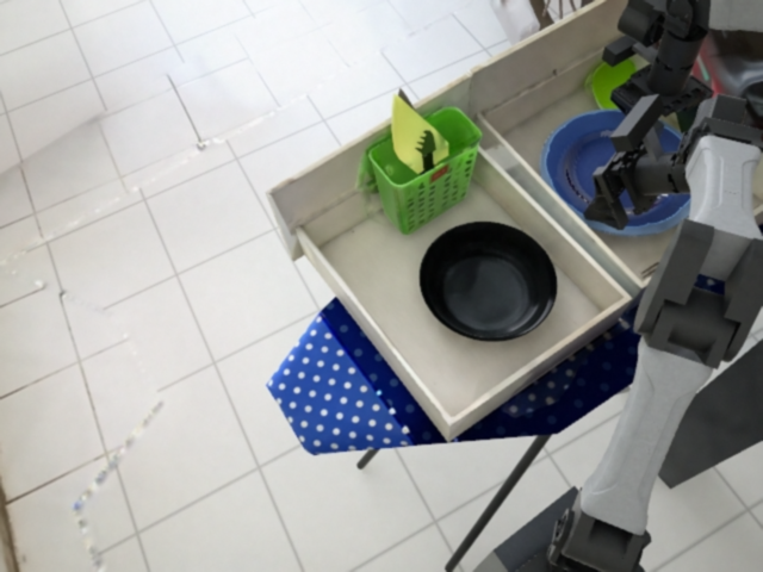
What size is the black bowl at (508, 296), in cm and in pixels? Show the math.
Actual span ≈ 20.1 cm
Edge pixels: (419, 281), (556, 281)
Span in pixels = 556 − 419 = 137 px
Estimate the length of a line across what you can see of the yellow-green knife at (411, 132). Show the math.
Actual span ≈ 6.4 cm
Edge pixels: (394, 150), (424, 120)
Span in pixels = √((424 − 394)² + (150 − 120)²) = 42 px
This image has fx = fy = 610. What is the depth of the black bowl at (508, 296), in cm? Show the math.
Depth = focal length × actual span ÷ span in pixels = 610 × 20.1 ÷ 137 = 89.5 cm
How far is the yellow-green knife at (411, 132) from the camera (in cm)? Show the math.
Depth = focal length × actual span ÷ span in pixels = 610 × 6.4 ÷ 42 = 93.0 cm
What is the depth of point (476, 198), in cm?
103.9
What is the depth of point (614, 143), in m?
0.806
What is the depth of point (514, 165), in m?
0.994
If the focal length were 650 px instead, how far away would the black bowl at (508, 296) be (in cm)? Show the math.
Depth = focal length × actual span ÷ span in pixels = 650 × 20.1 ÷ 137 = 95.4 cm
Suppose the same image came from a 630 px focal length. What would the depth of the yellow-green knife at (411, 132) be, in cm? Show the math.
Depth = focal length × actual span ÷ span in pixels = 630 × 6.4 ÷ 42 = 96.0 cm
